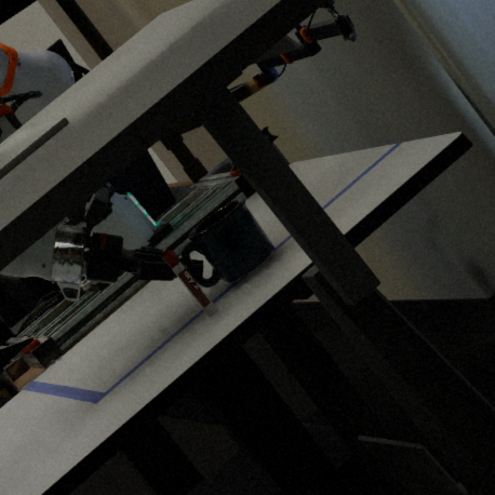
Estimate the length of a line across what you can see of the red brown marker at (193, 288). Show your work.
True span ≈ 9.2 cm
Opposite edges: (176, 266), (214, 314)
Span in pixels = √((214 − 176)² + (314 − 266)²) = 61 px
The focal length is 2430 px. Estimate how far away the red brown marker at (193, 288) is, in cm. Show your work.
Distance = focal length × true span / span in pixels = 2430 × 9.2 / 61 = 366.5 cm
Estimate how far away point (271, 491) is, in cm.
474.9
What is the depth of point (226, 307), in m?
3.595
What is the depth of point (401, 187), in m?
3.513
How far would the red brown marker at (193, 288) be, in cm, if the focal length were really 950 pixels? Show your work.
Distance = focal length × true span / span in pixels = 950 × 9.2 / 61 = 143.3 cm
